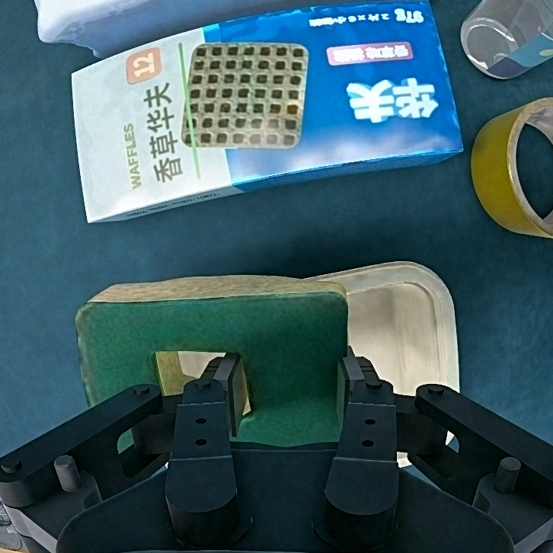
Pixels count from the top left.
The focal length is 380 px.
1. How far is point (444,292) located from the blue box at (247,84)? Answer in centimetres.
Roughly 14.9 centimetres in a straight line.
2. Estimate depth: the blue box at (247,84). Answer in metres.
0.181 metres.
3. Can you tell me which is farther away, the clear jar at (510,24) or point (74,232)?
Point (74,232) is more distant.
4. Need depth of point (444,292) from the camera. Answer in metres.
Around 0.186 metres.
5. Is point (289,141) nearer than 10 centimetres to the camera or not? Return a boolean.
False
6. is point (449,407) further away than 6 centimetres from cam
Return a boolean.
True
